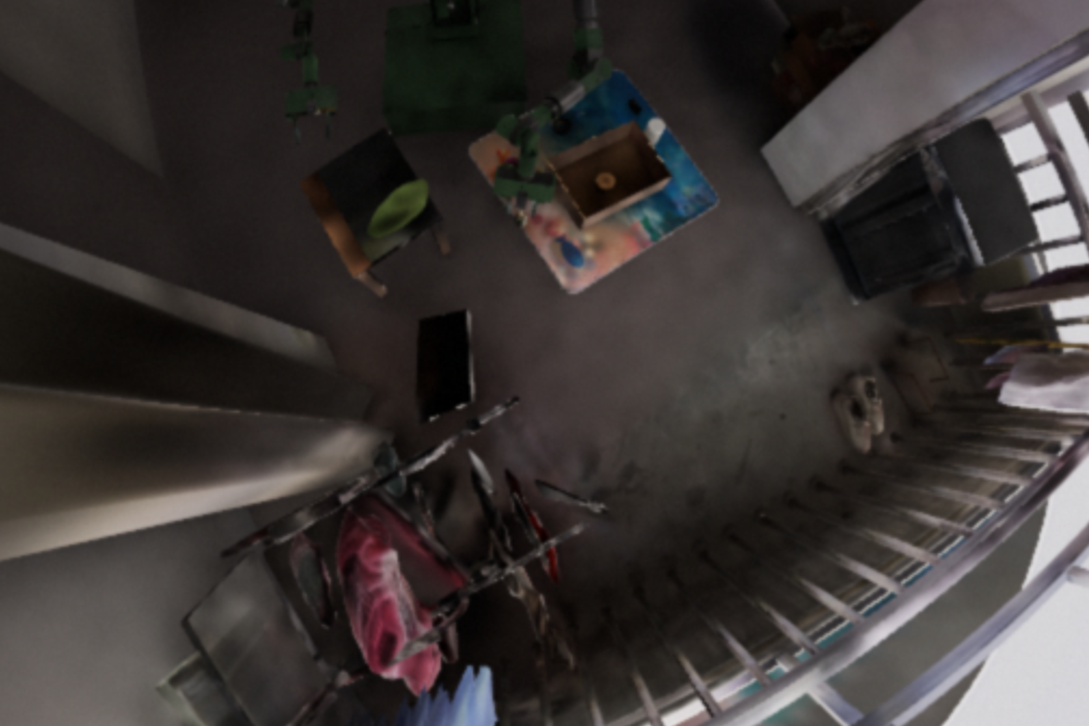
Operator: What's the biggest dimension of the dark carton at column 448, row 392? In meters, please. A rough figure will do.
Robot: 0.3
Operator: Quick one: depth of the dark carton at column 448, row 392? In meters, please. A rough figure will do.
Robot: 1.9
